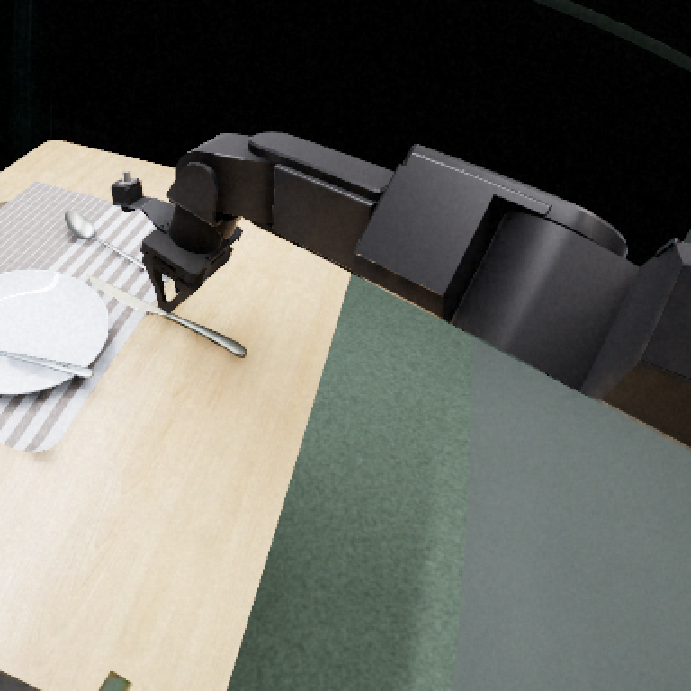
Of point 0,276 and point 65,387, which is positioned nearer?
point 65,387

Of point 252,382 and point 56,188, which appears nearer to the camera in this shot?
point 252,382

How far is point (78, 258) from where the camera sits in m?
0.70

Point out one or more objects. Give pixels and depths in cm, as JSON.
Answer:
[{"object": "table knife", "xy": [119, 292], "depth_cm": 66.8}, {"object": "white plate", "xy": [4, 312], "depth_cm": 59.1}]

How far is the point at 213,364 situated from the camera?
24.76 inches

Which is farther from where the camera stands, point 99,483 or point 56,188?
point 56,188

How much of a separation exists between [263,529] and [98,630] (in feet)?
0.56

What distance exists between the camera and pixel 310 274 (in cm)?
80.0

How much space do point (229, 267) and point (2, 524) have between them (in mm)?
453

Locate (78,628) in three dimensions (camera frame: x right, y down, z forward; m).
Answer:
(-0.204, 0.221, 0.381)

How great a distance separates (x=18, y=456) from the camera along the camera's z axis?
47.5cm

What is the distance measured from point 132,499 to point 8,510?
11.4cm

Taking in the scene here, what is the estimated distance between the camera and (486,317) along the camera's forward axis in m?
0.35

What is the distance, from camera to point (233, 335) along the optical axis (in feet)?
2.20

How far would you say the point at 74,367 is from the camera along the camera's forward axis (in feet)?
1.77

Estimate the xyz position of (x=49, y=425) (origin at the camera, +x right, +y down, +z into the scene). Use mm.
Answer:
(-284, 79, 507)

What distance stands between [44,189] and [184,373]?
0.44 metres

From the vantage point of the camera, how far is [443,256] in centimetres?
37.5
